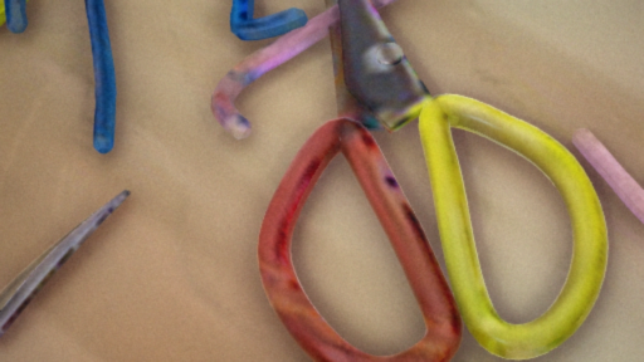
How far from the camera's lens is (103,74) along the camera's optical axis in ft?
1.444

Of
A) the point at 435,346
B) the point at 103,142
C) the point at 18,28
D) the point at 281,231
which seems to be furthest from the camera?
the point at 18,28

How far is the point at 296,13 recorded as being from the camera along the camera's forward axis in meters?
0.439

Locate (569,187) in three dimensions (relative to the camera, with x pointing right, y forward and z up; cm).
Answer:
(7.1, 39.9, -0.2)

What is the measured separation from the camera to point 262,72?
0.437 metres

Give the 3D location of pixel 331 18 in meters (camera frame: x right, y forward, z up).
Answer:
(0.003, 0.443, 0.052)

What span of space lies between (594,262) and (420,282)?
0.048 meters

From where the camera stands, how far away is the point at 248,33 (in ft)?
1.448

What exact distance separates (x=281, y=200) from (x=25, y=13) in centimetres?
11.7

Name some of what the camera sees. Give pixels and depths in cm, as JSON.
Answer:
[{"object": "large scissors", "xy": [394, 98], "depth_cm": 42.1}, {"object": "small steel scissors", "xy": [35, 277], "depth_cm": 40.2}]

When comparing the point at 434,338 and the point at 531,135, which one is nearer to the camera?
the point at 434,338

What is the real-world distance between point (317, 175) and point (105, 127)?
0.069m

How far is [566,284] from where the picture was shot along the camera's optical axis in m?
0.383

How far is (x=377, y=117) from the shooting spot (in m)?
0.418

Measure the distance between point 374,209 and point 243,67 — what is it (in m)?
0.066

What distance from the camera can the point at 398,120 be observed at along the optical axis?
41.7 centimetres

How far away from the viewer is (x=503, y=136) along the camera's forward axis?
411 millimetres

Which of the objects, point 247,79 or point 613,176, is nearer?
point 613,176
